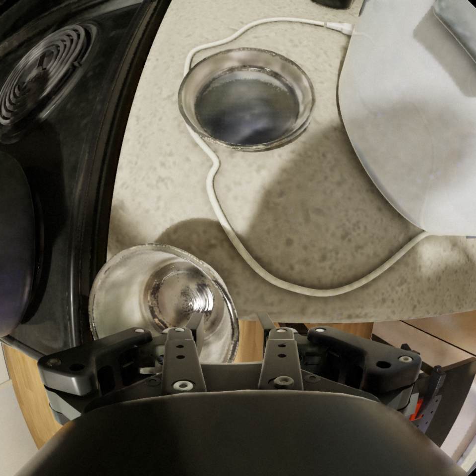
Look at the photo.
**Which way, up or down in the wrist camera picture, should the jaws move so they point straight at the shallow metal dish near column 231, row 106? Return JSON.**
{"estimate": "up"}

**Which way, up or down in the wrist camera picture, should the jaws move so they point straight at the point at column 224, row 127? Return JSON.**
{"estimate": "up"}

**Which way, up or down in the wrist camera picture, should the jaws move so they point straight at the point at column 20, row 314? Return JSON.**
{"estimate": "down"}

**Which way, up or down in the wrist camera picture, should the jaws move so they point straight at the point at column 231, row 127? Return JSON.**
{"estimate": "up"}

